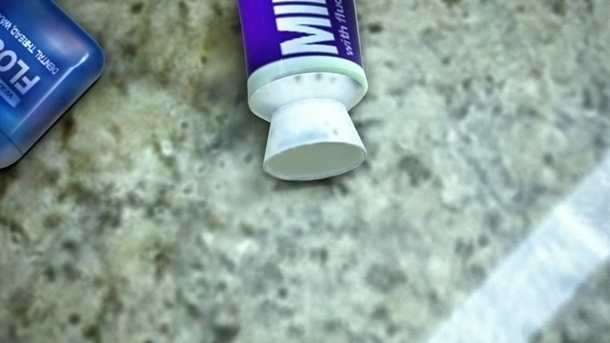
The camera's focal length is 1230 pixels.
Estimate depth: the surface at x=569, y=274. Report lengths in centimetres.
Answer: The z-distance from the camera to the surface at x=569, y=274 is 38.3 centimetres.
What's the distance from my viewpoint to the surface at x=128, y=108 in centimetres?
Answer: The surface at x=128, y=108 appears at a camera distance of 39.8 centimetres.
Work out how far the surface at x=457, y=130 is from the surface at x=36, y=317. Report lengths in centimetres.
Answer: The estimated distance from the surface at x=36, y=317 to the surface at x=457, y=130 is 14.5 centimetres.
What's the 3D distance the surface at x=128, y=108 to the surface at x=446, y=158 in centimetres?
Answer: The 3D distance between the surface at x=128, y=108 and the surface at x=446, y=158 comes to 10.3 centimetres.
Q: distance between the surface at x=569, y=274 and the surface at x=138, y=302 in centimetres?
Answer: The real-world distance between the surface at x=569, y=274 and the surface at x=138, y=302 is approximately 13.4 centimetres.
